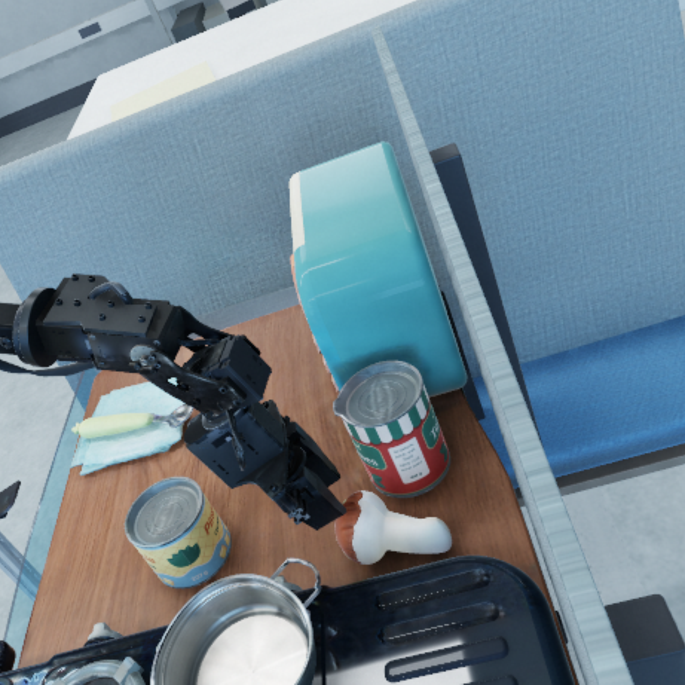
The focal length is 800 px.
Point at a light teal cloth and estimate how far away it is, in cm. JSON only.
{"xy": [89, 449], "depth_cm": 79.6}
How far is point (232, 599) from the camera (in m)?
0.504
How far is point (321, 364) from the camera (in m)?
0.774
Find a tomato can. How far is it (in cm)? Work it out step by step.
Position in the image: (373, 395)
Opposite edges: (364, 368), (426, 491)
Apparent size = sqrt((426 - 364)**2 + (491 - 368)**2) = 138 px
Physical size ~ 10.4 cm
Distance = focal length * physical size / apparent size = 800 * 10.4 / 138 = 60.3 cm
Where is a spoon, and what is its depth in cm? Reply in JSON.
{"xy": [131, 422], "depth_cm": 78.3}
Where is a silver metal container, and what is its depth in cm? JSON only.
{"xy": [257, 638], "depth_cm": 49.3}
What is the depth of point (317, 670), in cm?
47.6
